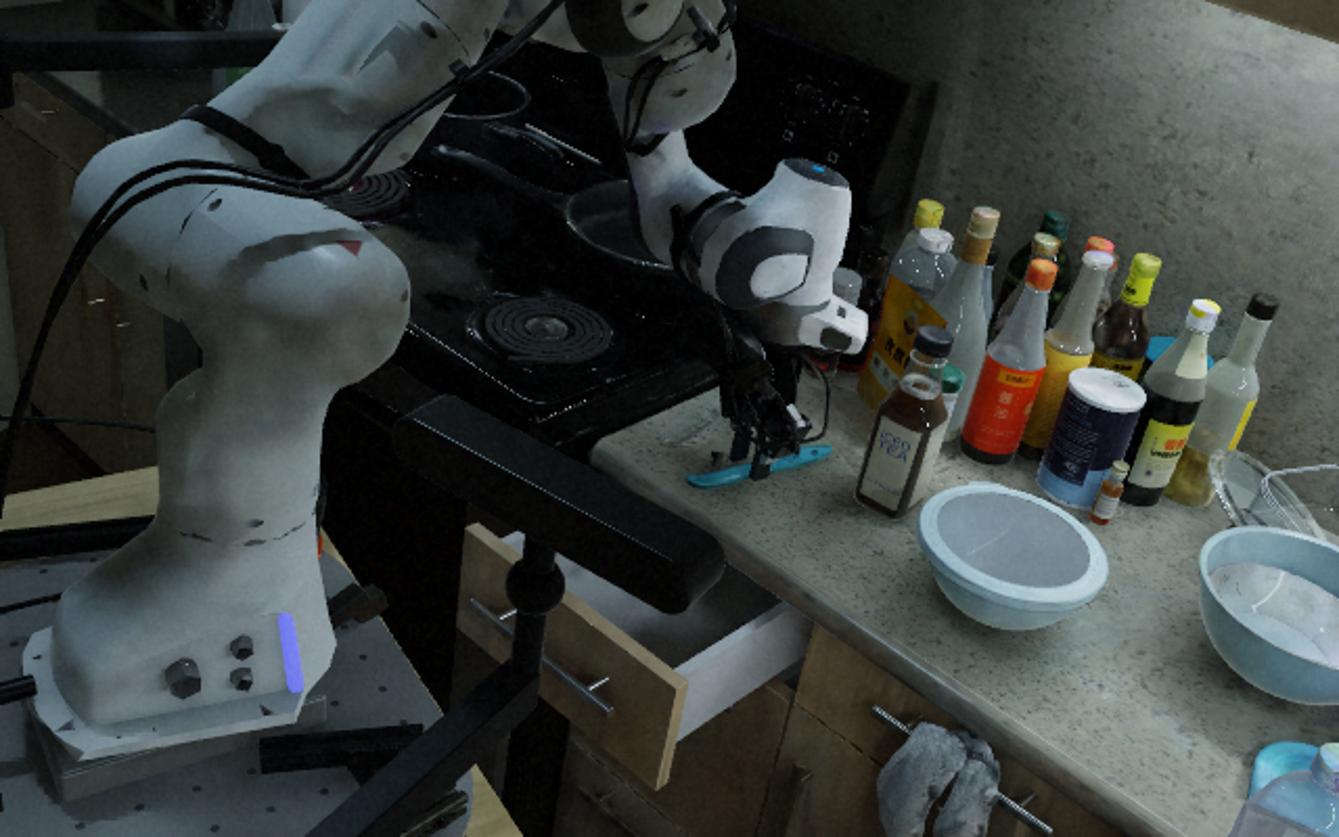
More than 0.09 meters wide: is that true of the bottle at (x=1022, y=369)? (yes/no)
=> no
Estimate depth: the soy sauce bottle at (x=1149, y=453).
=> around 1.59 meters
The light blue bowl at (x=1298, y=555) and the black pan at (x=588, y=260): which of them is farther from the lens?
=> the black pan
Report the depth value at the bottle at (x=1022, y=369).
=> around 1.58 meters
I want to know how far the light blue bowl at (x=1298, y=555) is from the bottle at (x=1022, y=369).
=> around 0.35 meters
